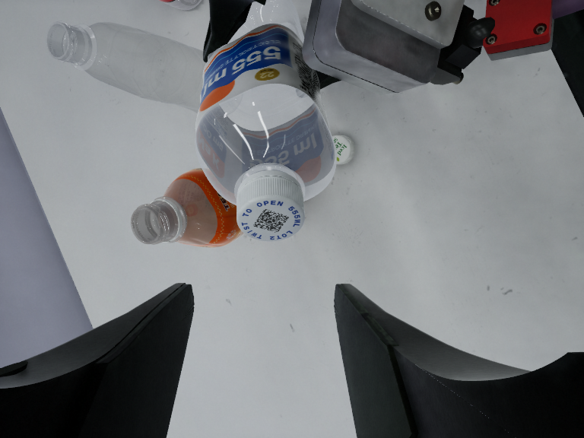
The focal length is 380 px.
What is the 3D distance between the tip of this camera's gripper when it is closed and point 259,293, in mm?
352

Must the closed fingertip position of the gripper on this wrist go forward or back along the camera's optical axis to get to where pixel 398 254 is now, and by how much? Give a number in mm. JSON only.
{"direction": "forward", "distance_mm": 262}

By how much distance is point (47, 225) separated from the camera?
666mm

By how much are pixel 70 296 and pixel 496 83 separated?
2.255 feet

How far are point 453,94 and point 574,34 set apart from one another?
0.329 feet

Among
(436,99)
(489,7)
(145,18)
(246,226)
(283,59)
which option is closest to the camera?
(489,7)

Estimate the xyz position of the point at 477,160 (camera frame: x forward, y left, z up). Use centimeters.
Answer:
(35.7, -17.3, 5.4)

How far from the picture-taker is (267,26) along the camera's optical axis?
214 millimetres

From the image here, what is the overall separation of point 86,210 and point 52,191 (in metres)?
0.082

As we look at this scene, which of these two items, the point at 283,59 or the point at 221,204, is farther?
the point at 221,204

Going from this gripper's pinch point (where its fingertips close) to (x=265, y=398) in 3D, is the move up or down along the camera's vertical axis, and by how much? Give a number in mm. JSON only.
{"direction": "down", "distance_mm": 214}

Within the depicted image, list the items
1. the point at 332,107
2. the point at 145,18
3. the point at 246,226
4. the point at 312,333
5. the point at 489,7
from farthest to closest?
the point at 145,18 → the point at 312,333 → the point at 332,107 → the point at 246,226 → the point at 489,7

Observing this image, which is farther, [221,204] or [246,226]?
[221,204]

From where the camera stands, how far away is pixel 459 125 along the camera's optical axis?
0.359 m

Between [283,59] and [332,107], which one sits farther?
[332,107]

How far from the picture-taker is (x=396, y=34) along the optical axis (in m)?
0.122

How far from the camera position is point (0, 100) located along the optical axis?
64.4 centimetres

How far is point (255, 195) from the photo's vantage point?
0.157 m

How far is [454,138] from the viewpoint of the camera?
362mm

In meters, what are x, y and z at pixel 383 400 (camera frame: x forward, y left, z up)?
(0.088, -0.021, -0.042)

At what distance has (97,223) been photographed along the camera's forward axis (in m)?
0.590

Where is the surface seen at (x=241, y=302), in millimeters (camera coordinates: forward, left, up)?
(497, 66, -108)

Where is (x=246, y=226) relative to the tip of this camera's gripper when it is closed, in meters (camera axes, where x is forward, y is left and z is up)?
(0.028, 0.008, 0.019)

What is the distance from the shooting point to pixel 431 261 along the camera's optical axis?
389 mm

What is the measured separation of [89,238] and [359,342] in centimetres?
59.9

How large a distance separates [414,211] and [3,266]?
1.981 feet

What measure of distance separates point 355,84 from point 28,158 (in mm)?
679
